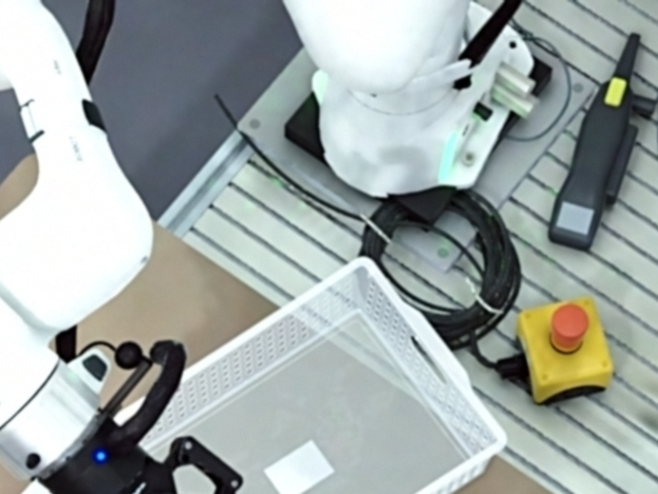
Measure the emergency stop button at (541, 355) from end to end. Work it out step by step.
Physical size ~ 10.2 cm
Endpoints: (498, 365), (606, 341)
Size in the image = sqrt((606 - 498)**2 + (365 - 341)**2) = 111 px
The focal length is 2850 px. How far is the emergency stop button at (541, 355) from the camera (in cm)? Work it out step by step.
Distance from the camera = focal length * physical size / size in the image = 2850 * 10.2 / 111 = 261.9 cm
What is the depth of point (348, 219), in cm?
273.2
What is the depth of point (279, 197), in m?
2.74
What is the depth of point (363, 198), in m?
2.72
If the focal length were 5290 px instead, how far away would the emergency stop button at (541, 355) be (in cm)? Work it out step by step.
Distance from the camera = focal length * physical size / size in the image = 5290 * 10.2 / 111 = 486.1 cm
